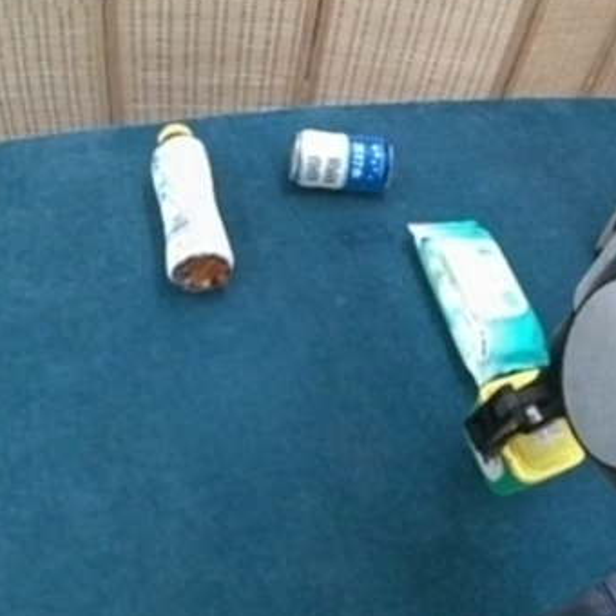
- Find the depth of the white bottle @ (174, 173). Answer in inches.
= 23.2
- Is the spot at (606, 256) nearer the camera than the spot at (182, 247), or is it the reverse?
= spot at (606, 256)
- Hey, which is nearer the camera, the spot at (171, 214) or the spot at (441, 229)?
= spot at (171, 214)
